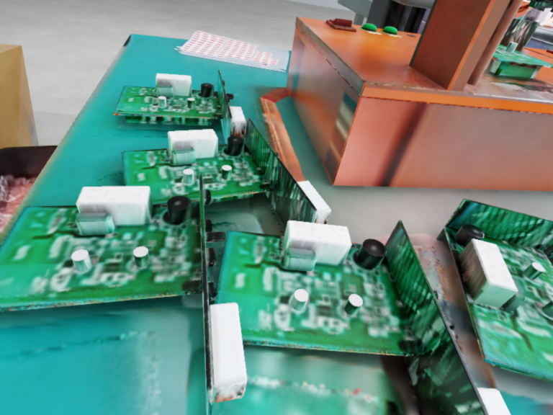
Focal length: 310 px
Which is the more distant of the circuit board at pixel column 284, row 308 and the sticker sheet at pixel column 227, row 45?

the sticker sheet

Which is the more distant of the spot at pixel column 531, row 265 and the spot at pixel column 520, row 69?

the spot at pixel column 520, row 69

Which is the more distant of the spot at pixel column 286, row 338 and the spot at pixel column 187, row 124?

the spot at pixel column 187, row 124

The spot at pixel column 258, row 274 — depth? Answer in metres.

0.139 m

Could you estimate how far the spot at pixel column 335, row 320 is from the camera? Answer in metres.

0.127 m

